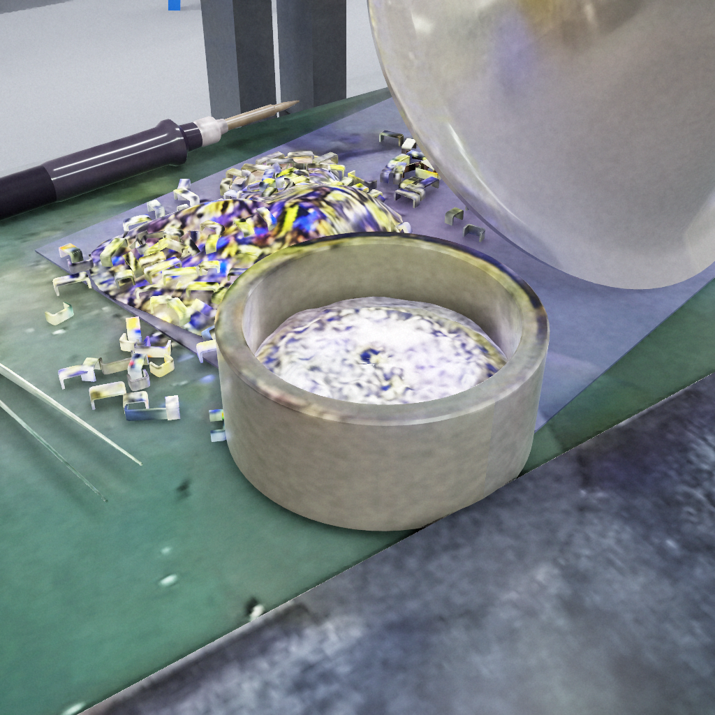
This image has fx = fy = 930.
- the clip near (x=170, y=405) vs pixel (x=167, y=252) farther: pixel (x=167, y=252)
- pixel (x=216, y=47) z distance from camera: 101.2 centimeters
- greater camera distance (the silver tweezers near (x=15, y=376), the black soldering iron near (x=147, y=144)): the black soldering iron
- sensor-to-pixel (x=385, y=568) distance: 25.4 centimeters
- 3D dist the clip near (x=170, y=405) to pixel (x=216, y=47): 79.1 centimeters
